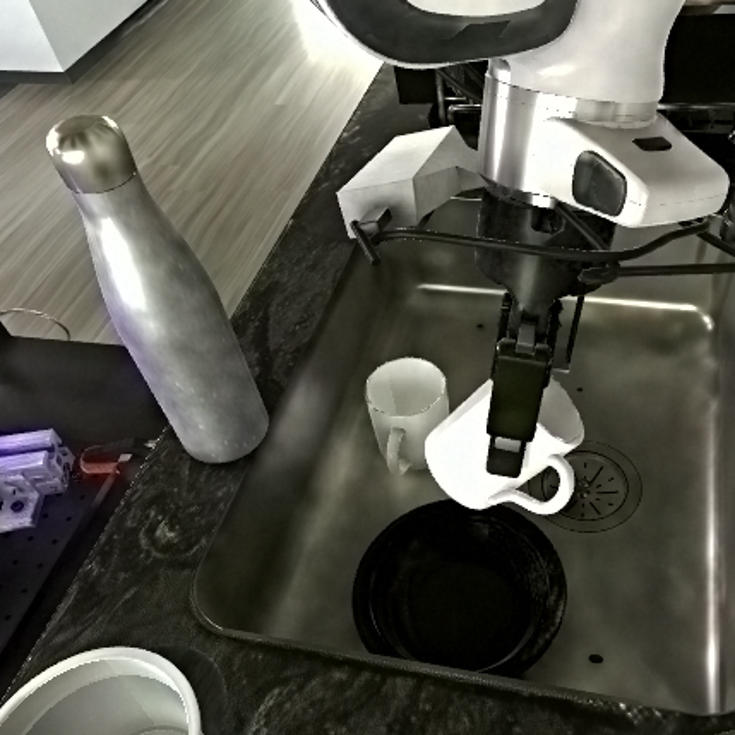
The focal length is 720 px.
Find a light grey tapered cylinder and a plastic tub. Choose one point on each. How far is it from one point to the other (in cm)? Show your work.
Light grey tapered cylinder: pixel (182, 369), depth: about 49.0 cm
Plastic tub: pixel (117, 717), depth: about 43.0 cm
Offset across the image: about 21.3 cm
Depth offset = 49.0 - 43.0 = 6.0 cm
Total distance = sqrt(offset across the image^2 + depth offset^2) = sqrt(21.3^2 + 6.0^2) = 22.1 cm
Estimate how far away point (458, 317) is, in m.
0.878
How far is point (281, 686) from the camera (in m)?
0.457
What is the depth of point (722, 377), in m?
0.742
